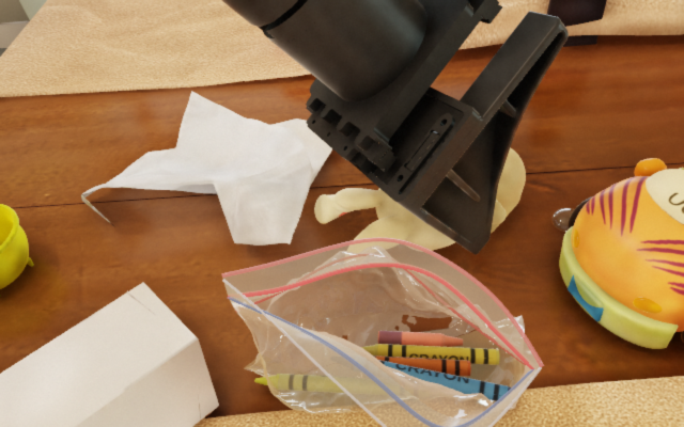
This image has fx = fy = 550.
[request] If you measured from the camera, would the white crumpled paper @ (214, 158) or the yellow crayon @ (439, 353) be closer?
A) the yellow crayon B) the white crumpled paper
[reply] A) the yellow crayon
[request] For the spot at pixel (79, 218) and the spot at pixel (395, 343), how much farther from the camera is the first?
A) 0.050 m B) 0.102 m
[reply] B) 0.102 m
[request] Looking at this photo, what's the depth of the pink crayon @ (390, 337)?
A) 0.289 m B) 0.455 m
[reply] A) 0.289 m
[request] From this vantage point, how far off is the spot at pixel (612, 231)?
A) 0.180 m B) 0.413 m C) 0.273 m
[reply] C) 0.273 m
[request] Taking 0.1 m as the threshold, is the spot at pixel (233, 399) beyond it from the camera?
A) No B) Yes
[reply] B) Yes
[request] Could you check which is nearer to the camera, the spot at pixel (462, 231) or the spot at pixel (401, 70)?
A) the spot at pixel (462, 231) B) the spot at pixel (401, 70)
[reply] B) the spot at pixel (401, 70)
